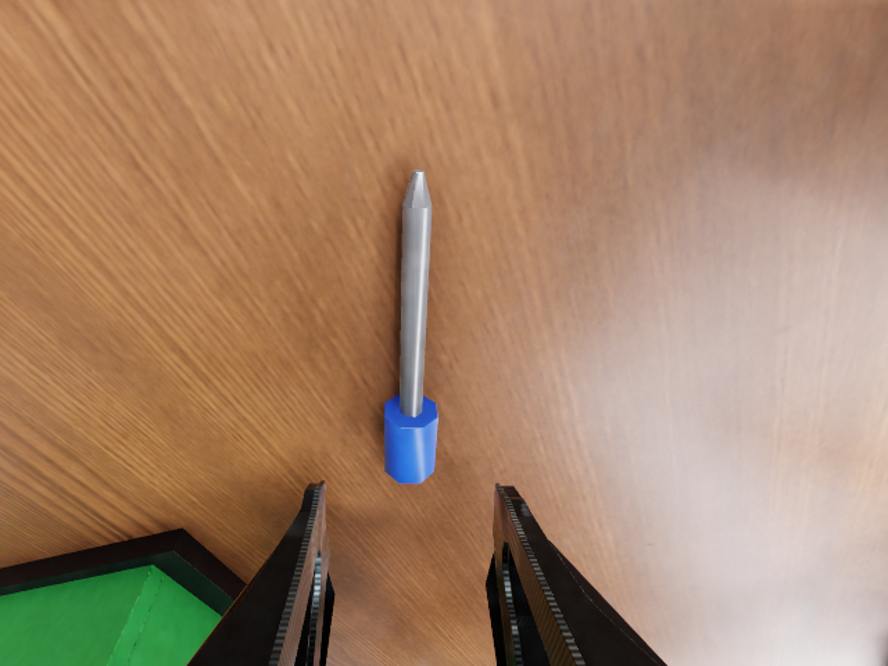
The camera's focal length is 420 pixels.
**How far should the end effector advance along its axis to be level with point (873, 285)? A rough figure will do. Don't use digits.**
three centimetres

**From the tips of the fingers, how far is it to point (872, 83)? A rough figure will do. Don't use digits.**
fourteen centimetres

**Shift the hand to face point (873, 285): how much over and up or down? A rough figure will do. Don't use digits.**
right by thirteen centimetres and up by five centimetres

